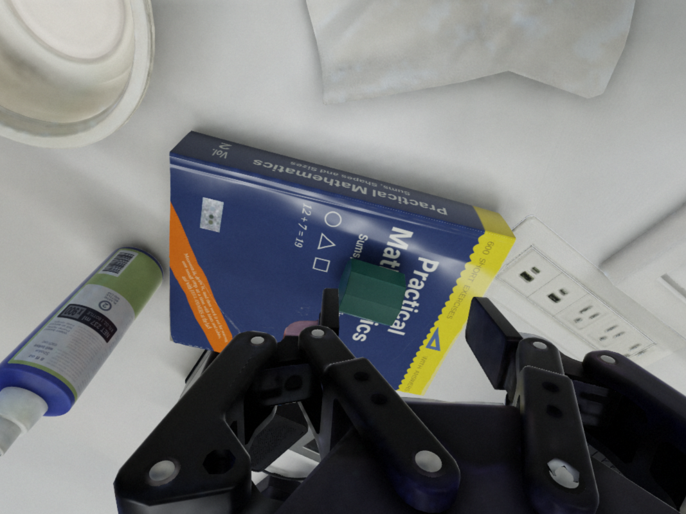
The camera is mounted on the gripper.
> which one is more distant the spray bottle located at (73, 330) or the surface at (222, 338)
A: the surface at (222, 338)
B: the spray bottle located at (73, 330)
A
> How much distance separates the camera from the dark green block located at (367, 283)?
A: 156 millimetres
B: 98 millimetres
C: 250 millimetres
C
> how much further is the surface at (685, 222) than the surface at (216, 505) from the cam
A: 208 millimetres
B: 453 millimetres
C: 985 millimetres
D: 95 millimetres
A
> Which of the surface at (101, 51) and the surface at (532, 239) is at the front, depth-wise?
A: the surface at (532, 239)
B: the surface at (101, 51)
B
> Can you measure the surface at (366, 447) to the spray bottle located at (73, 330)?
A: 150 millimetres
B: 258 millimetres
B
